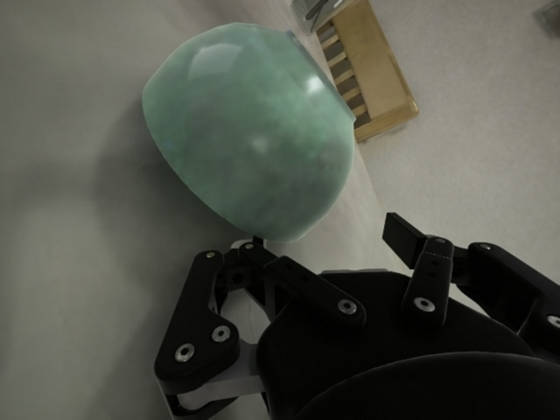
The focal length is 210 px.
- the mint green bowl located at <277, 121> camera depth: 9.2 cm
- the chair located at <385, 85> observed depth: 56.2 cm
- point <484, 225> distance from lens: 49.1 cm
- point <64, 388> distance from viewpoint: 7.7 cm
- range to point <122, 151>: 11.8 cm
- point <357, 197>-point <146, 209> closer to camera: point <146, 209>
